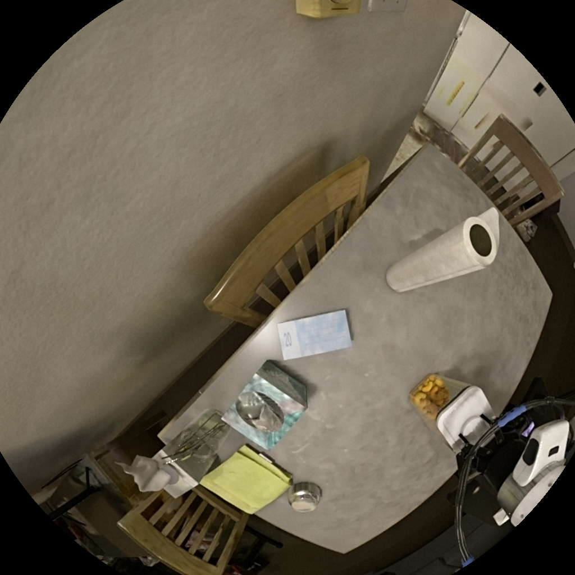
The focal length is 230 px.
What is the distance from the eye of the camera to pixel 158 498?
2.043 feet

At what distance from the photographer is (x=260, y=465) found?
42.2 cm

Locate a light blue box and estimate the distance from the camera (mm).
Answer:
(313, 333), 402 mm

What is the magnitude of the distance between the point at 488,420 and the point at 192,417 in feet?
2.088

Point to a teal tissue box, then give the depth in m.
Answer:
(262, 400), 0.346 m

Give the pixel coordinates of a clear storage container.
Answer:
(427, 406)

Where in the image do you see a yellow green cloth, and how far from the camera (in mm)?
(264, 483), 412 mm

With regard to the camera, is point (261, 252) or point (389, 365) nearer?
point (261, 252)

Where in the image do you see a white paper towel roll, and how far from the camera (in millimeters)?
(460,256), 227 millimeters

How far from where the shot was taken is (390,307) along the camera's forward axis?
1.570 feet

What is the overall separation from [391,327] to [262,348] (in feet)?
0.957

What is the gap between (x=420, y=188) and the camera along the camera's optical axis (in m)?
0.512

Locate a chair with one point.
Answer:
(331,201)

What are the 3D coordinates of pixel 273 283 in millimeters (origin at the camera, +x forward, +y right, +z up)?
(1174, -74, 19)

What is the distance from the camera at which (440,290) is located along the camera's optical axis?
0.475 metres

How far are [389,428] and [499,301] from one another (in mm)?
473

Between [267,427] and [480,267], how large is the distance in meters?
0.399

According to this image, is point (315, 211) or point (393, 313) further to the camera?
point (393, 313)

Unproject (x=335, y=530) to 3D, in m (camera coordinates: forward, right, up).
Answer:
(0.394, 0.145, -0.736)

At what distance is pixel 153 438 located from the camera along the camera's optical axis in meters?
1.176

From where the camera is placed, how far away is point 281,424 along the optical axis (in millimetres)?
339

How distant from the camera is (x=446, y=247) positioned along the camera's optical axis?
0.250 m

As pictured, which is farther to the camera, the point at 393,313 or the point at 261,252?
the point at 393,313
